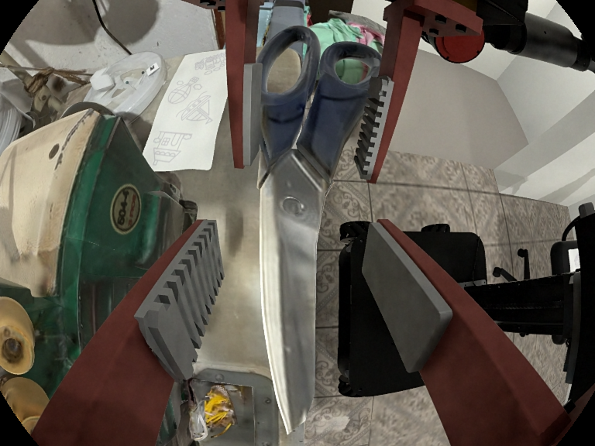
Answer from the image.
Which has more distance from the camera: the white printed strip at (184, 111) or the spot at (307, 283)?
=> The white printed strip at (184, 111).
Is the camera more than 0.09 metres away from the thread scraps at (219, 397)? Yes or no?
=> Yes.
